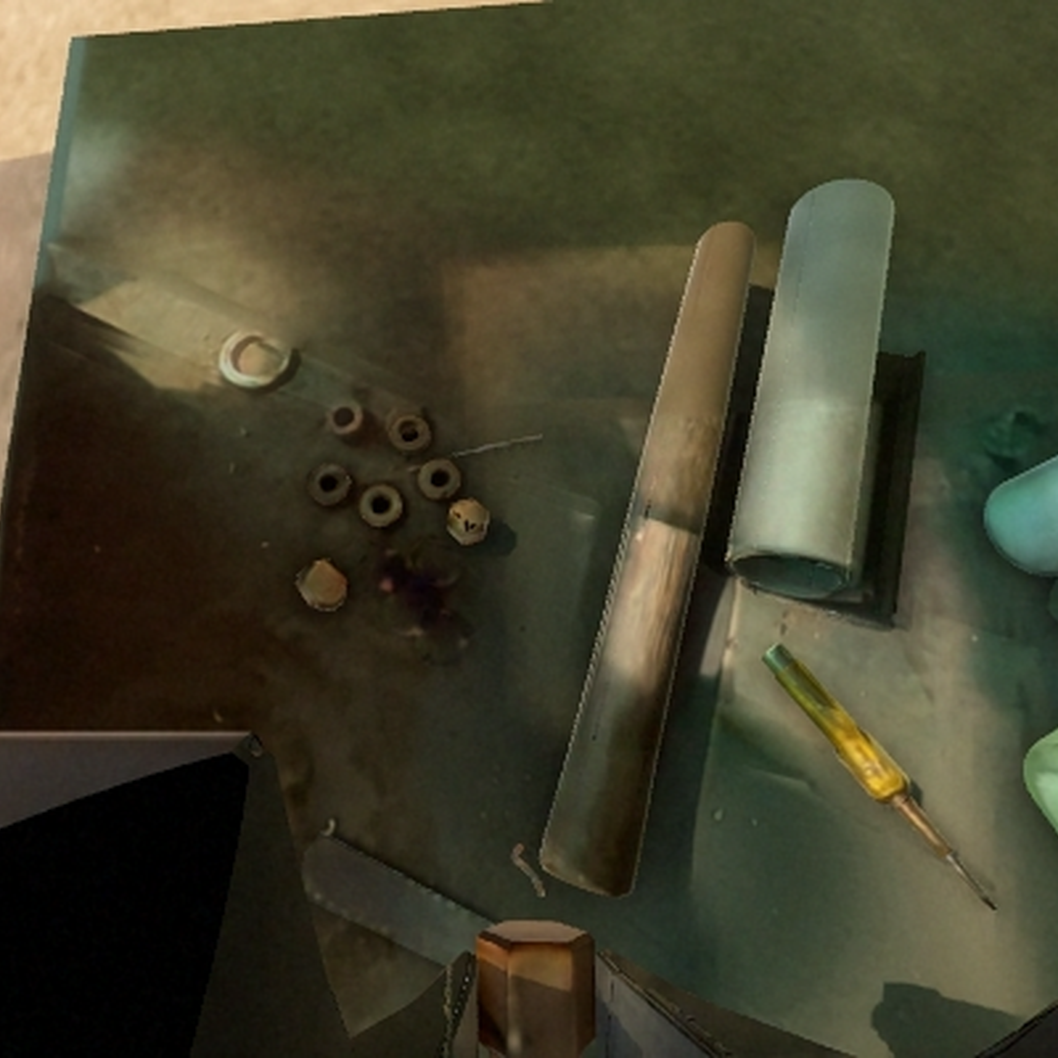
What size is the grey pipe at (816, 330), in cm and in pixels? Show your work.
Real span ≈ 19.4 cm
Edge pixels: (784, 589), (836, 180)
Span in the image = √((836 - 784)² + (589 - 180)²) = 412 px
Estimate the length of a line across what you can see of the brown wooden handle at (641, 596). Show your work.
Real span ≈ 29.7 cm
Edge pixels: (583, 888), (715, 225)
Span in the image = √((715 - 583)² + (888 - 225)²) = 676 px
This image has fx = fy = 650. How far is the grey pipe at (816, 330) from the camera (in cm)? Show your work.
Depth = focal length · real span / span in the image = 650 · 19.4 / 412 = 30.6 cm
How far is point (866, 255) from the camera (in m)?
0.29
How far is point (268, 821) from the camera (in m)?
0.02
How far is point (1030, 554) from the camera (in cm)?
28.3
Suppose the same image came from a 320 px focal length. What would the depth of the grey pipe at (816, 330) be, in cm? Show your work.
Depth = focal length · real span / span in the image = 320 · 19.4 / 412 = 15.1 cm
